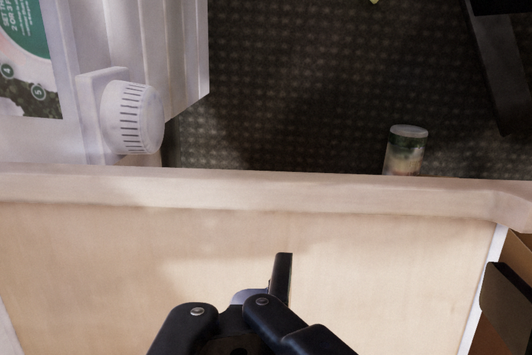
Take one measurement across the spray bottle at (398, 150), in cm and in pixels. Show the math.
True size ≈ 8.4 cm
Opposite edges: (386, 148), (423, 155)
Apparent size = √((423 − 386)² + (155 − 148)²) = 38 px
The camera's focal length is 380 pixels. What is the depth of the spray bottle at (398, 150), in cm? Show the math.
Distance from the camera = focal length × true size ÷ apparent size = 380 × 8.4 ÷ 38 = 84.0 cm
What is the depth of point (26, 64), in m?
0.283
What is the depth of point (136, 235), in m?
0.245
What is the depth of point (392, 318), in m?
0.271
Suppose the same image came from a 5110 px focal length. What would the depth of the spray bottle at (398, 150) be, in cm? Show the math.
Distance from the camera = focal length × true size ÷ apparent size = 5110 × 8.4 ÷ 38 = 1129.6 cm
